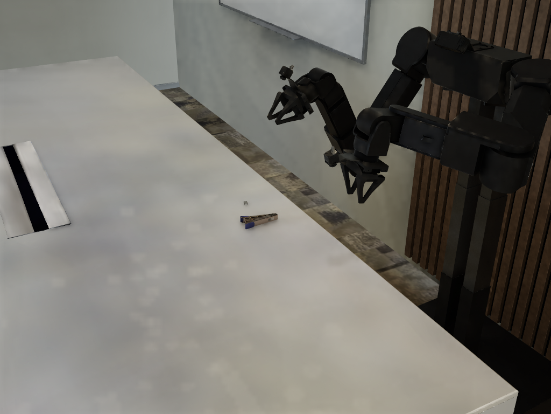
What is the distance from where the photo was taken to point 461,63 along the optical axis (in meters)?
1.664

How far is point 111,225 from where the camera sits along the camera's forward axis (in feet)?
4.989

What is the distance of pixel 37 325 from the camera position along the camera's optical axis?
118.5 cm

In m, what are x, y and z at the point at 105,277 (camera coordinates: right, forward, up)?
(-0.359, 1.326, -0.148)

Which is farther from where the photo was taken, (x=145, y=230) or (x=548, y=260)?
(x=548, y=260)

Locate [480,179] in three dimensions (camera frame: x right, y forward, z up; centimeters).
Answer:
(42.7, 130.9, 5.8)

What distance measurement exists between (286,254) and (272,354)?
332 millimetres

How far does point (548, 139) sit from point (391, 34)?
1.012 meters

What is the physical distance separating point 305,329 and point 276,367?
117mm

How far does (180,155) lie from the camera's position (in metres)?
1.893

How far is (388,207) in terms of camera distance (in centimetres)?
333.9

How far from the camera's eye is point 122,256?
139.6 centimetres

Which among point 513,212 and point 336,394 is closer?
point 336,394

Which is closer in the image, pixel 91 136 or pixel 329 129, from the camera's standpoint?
pixel 329 129

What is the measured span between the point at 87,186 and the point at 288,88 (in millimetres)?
610

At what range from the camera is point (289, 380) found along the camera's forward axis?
1.058 m

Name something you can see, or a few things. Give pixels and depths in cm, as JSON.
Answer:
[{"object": "stapler", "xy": [252, 222], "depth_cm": 150.6}]

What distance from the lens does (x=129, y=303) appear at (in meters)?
1.247
